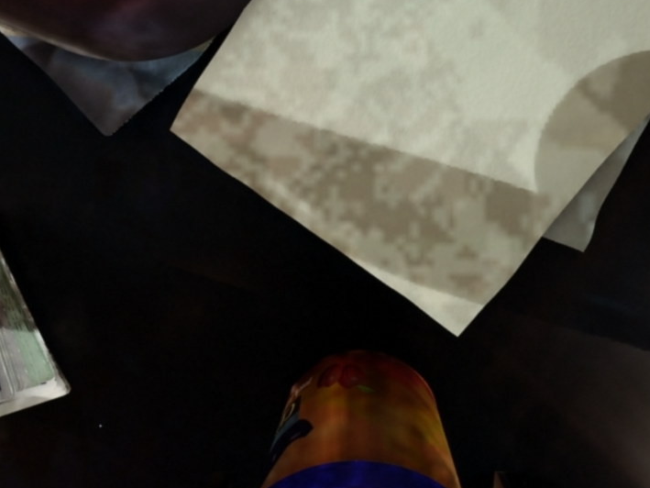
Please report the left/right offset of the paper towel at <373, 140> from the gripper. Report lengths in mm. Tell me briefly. Looks like 4 millimeters to the right.
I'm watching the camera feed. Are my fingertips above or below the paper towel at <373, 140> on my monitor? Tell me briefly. In the photo, the fingertips are below the paper towel at <373, 140>.
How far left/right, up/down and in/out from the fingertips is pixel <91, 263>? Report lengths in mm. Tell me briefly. 136 millimeters to the left, 62 millimeters up and 42 millimeters forward in the hand's frame.
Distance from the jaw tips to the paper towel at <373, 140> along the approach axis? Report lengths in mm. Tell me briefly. I'd say 38 millimeters.
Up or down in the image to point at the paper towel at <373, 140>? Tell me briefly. Up in the wrist-cam view.
